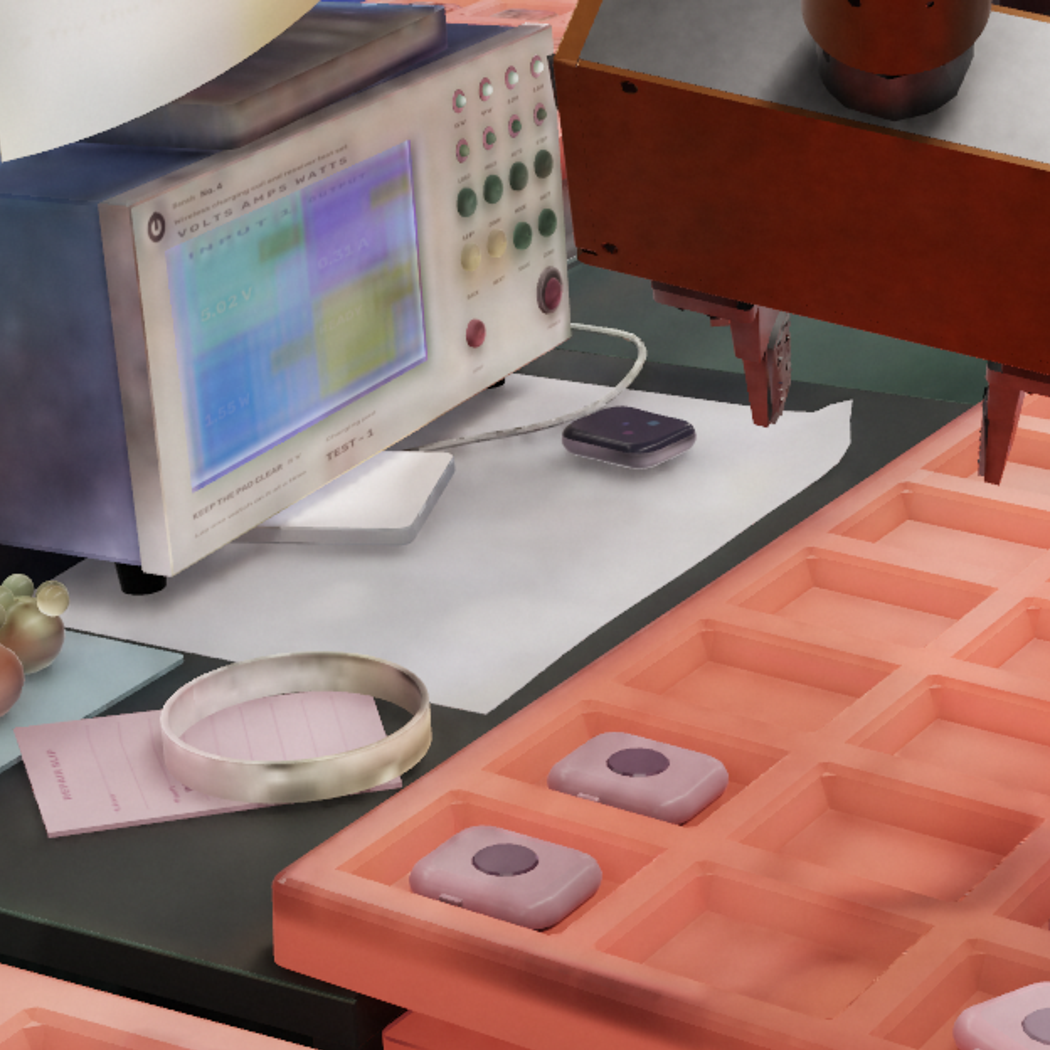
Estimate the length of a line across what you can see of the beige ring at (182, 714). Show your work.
Actual size ~ 8.1 cm
Opposite edges: (163, 740), (430, 714)
Size in pixels = sqrt((430 - 163)**2 + (740 - 714)**2) = 268 px
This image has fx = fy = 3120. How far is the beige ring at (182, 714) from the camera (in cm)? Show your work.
Depth = focal length * actual size / size in pixels = 3120 * 8.1 / 268 = 94.3 cm
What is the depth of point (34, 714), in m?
1.00
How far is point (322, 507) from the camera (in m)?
1.15
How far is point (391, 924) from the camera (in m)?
0.81
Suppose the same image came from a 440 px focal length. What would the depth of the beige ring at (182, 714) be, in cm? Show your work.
Depth = focal length * actual size / size in pixels = 440 * 8.1 / 268 = 13.3 cm
